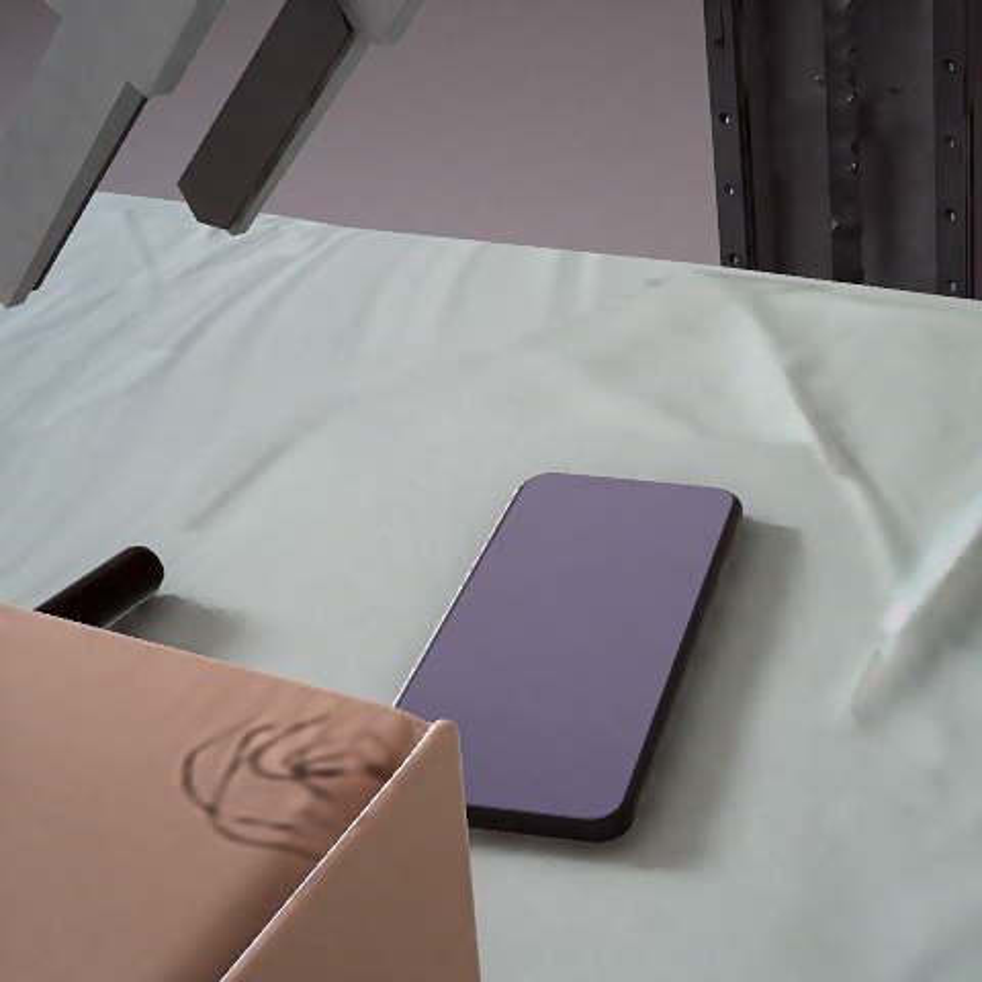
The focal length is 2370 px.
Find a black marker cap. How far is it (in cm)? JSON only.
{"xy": [91, 602], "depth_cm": 63.6}
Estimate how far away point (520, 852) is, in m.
0.557
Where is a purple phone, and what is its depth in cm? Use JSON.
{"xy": [567, 565], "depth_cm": 64.3}
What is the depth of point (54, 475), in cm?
72.2
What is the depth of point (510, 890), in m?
0.546
